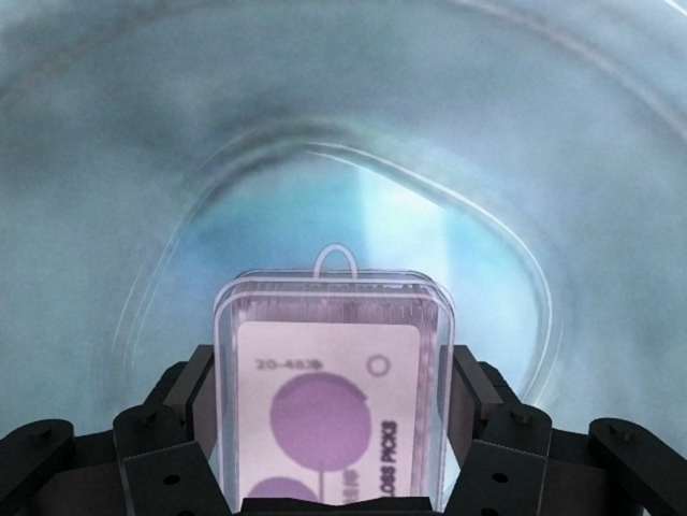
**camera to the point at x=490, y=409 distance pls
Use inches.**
~4.7in

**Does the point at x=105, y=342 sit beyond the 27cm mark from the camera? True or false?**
false

